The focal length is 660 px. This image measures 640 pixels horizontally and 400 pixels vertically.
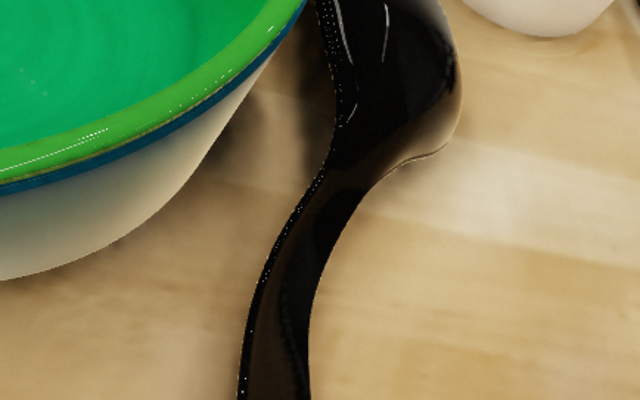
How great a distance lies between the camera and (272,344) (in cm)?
11.4

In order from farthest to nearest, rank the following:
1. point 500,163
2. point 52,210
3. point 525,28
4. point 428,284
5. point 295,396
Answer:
1. point 525,28
2. point 500,163
3. point 428,284
4. point 295,396
5. point 52,210

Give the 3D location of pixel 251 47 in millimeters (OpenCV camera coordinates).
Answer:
(-8, -19, 83)

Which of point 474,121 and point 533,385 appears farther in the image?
point 474,121

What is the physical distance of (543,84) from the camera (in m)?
0.17

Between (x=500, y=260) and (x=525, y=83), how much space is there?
2.12 inches

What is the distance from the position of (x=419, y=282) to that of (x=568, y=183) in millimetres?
50

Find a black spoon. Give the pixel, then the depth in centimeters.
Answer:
(372, 74), 11.9 centimeters

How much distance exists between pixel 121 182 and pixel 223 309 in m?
0.05

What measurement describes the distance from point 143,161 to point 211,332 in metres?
0.05

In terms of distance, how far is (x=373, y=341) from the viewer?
0.13m

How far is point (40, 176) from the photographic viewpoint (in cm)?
7.1

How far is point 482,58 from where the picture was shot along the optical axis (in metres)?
0.17

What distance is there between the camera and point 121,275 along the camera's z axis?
0.12 m

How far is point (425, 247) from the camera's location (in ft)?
0.46

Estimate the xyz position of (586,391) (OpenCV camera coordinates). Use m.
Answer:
(0.055, 0.039, 0.132)

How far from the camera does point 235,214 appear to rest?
0.442ft

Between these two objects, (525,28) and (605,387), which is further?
(525,28)
